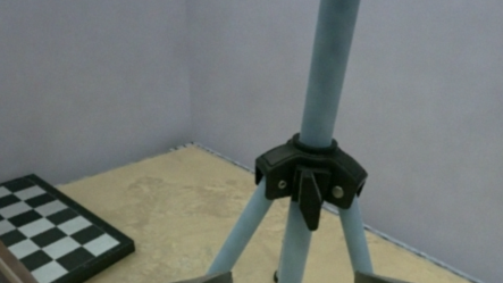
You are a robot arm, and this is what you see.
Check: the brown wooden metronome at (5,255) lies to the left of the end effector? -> Yep
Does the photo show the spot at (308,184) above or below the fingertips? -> The spot at (308,184) appears above the fingertips in the photo.
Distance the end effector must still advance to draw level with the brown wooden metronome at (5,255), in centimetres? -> Roughly 9.3 centimetres ahead of the tips.
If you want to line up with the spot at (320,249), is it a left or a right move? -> From what I can see, right.
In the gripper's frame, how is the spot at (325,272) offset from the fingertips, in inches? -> Shift 1.9 inches right, 11.3 inches down and 10.4 inches forward.
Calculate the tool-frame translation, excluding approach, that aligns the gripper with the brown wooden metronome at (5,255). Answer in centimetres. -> Go 22.9 centimetres left and 8.5 centimetres down.
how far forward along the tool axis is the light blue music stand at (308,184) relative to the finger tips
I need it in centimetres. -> About 4.3 centimetres, forward only.
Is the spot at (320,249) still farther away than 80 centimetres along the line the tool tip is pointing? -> Nope
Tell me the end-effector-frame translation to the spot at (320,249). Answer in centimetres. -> The fingertips will meet the spot at (320,249) after a gripper-frame move of 4.5 centimetres right, 28.7 centimetres down and 31.7 centimetres forward.
